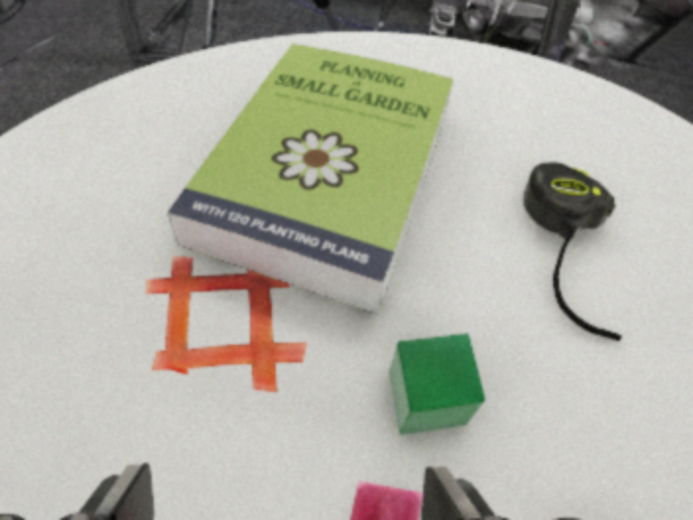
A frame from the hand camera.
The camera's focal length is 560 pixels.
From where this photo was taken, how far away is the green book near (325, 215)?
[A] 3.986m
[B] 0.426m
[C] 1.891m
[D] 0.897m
[B] 0.426m
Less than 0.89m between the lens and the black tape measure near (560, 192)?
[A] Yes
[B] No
[A] Yes
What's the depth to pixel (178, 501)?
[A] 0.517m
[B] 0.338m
[B] 0.338m
